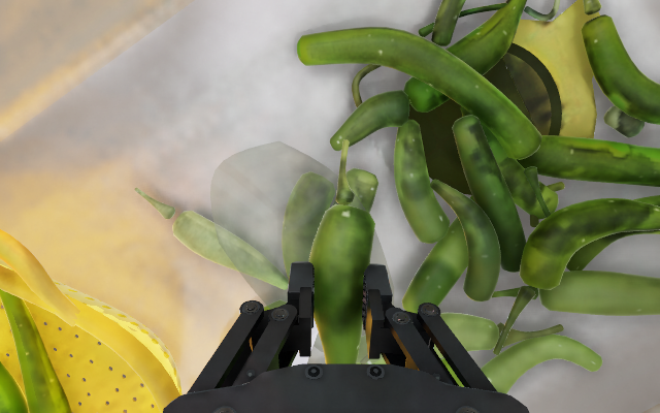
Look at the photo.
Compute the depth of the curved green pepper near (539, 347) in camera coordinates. Roughly 243 millimeters
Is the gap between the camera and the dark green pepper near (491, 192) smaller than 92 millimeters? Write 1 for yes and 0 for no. 0
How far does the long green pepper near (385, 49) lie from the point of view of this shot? Roughly 221 millimeters
